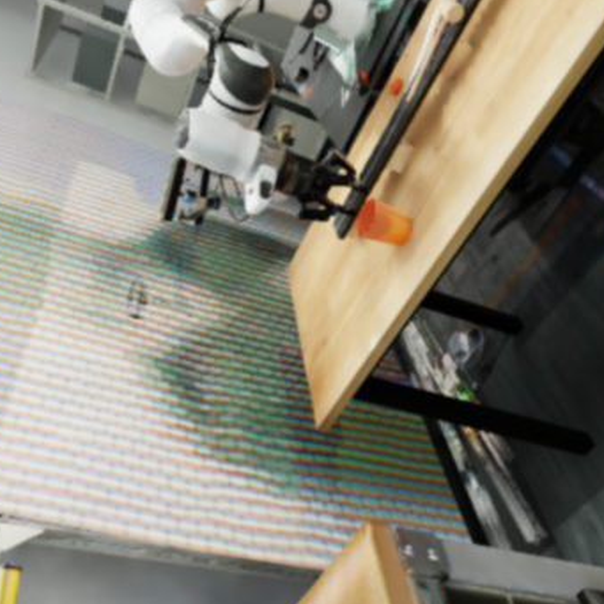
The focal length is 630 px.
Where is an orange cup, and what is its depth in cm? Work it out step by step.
Pixel: (378, 220)
Edges: (359, 214), (409, 239)
Size in pixels = √((409 − 359)² + (239 − 214)²) = 56 px
Real size ≈ 10.9 cm
Distance = focal length × real size / size in pixels = 630 × 10.9 / 56 = 122.6 cm
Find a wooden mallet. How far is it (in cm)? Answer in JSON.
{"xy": [454, 9], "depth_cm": 108.5}
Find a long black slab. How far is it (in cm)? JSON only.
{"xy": [454, 57], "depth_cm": 114.9}
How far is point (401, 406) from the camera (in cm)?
140.3
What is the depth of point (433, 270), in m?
1.098
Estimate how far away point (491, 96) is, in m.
1.051
